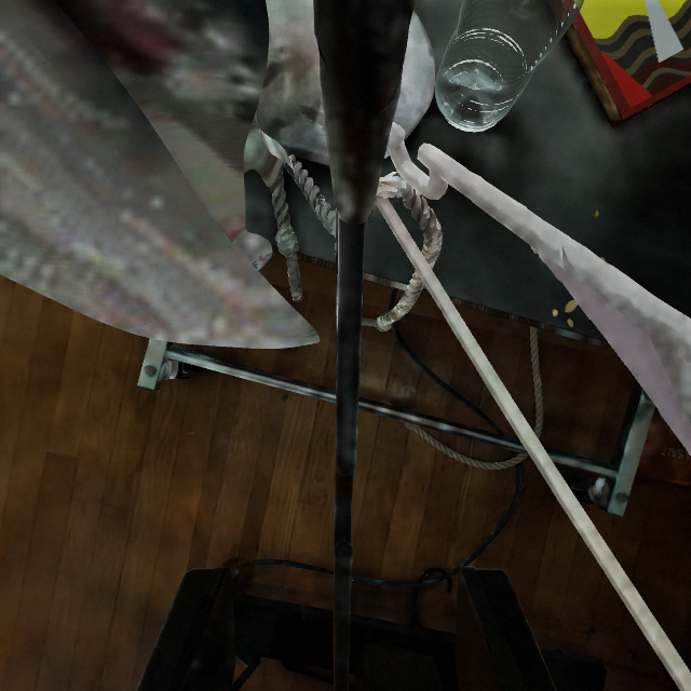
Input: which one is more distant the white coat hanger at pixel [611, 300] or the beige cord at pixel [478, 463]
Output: beige cord
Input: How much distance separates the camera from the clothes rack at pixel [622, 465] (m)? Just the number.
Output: 0.771
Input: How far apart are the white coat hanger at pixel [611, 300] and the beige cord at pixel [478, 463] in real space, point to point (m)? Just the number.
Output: 0.811
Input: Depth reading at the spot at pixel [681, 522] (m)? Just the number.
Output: 0.896
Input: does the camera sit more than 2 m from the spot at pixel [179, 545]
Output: No.
